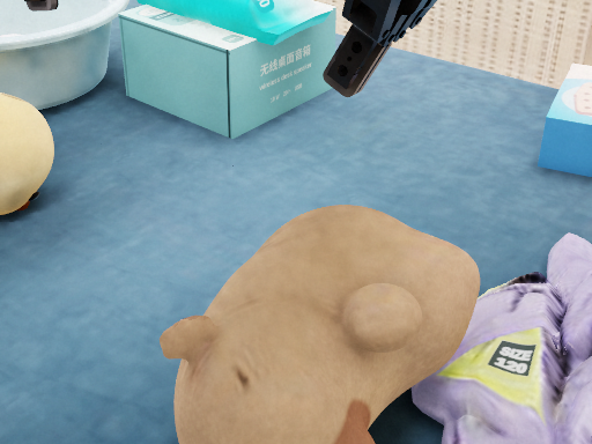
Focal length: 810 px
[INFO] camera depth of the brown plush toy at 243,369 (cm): 36.9
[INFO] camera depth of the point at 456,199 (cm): 70.5
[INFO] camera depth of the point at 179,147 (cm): 78.7
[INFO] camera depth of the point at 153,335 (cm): 55.7
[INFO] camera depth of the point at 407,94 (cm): 88.9
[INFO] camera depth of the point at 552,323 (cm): 51.1
